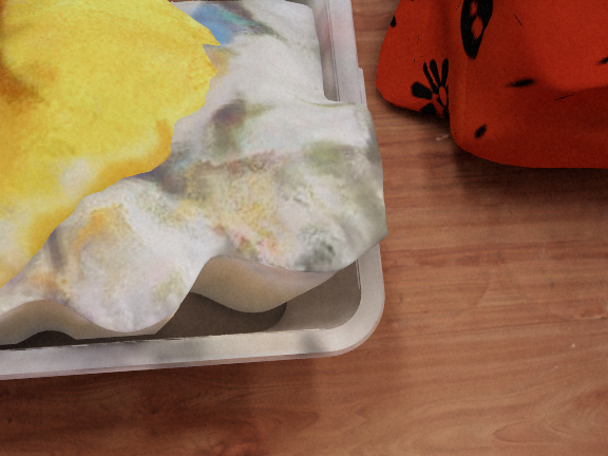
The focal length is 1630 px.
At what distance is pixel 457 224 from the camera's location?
1.077 m

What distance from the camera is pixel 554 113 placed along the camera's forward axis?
1.005 metres

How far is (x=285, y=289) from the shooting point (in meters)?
0.945

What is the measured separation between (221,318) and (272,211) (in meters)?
0.153

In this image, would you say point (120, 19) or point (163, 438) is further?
point (163, 438)

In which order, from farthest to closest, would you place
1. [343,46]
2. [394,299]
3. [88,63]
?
1. [394,299]
2. [343,46]
3. [88,63]

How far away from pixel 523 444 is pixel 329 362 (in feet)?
0.439

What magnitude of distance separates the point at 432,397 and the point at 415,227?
0.113m

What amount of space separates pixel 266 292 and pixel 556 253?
0.224 m

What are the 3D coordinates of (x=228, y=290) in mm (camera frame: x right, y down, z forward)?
(-46, 38, 995)

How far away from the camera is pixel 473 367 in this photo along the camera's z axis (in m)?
1.051

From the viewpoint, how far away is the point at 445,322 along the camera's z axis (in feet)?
3.468

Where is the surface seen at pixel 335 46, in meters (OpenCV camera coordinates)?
(0.019, -0.109, 0.987)

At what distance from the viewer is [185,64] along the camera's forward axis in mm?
938

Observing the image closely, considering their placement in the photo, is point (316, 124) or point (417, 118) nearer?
point (316, 124)

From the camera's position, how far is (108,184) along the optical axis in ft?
2.951

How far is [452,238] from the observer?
1074 millimetres

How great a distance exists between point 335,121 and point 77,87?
5.73 inches

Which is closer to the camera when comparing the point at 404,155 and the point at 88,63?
the point at 88,63

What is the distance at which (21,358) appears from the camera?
2.976ft

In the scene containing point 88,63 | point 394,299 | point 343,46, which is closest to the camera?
point 88,63

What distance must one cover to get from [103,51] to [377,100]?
23.9 cm

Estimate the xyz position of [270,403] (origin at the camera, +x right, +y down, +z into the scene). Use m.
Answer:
(-0.021, 0.111, 1.026)
